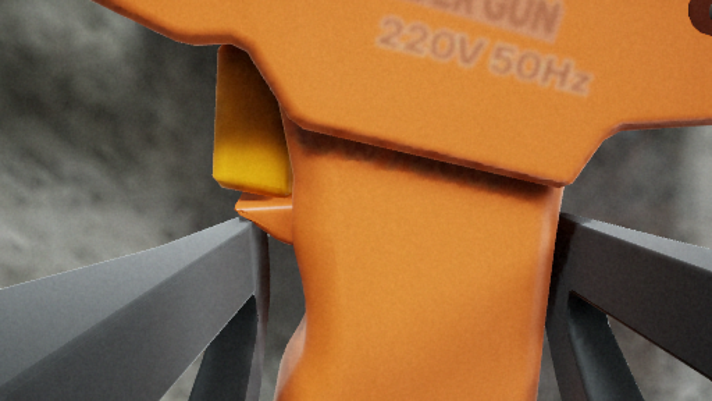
<question>Which one is less deep in the scene, point (702, 252) or point (63, 21)?</question>
<answer>Point (702, 252).</answer>
<question>what's the real distance point (531, 227) to point (511, 164)</question>
<answer>0.011 meters.</answer>
<question>Depth to point (511, 164), please.</question>
<answer>0.084 meters.</answer>
<question>Say the depth of point (709, 326).</question>
<answer>0.061 meters.</answer>
